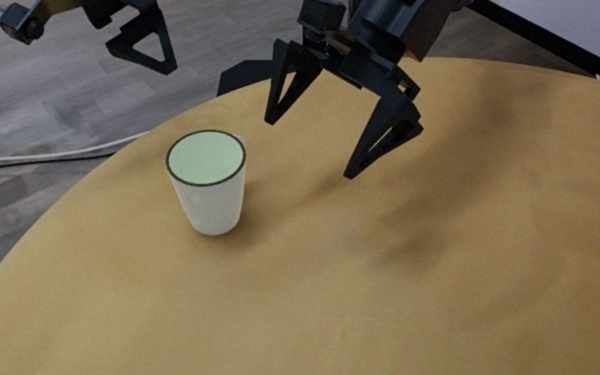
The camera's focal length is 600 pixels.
**Question:** Out of the spot at (29, 28) and the white mug near (199, 178), which one is the farther away?
**Answer:** The white mug near (199, 178), by depth.

**Question:** Estimate the distance between the camera and the spot at (397, 61). A rough figure will do.
**Answer:** 0.53 meters or so.

**Question:** Need to know if the spot at (271, 122) is further from the camera than the spot at (220, 92).
**Answer:** no

**Question:** Looking at this photo, would you say the spot at (326, 3) is nearer to the camera than the spot at (450, 9)?
**Answer:** yes

**Question:** Could you check if the spot at (285, 70) is closer to the camera than 0.31 meters?
**Answer:** no

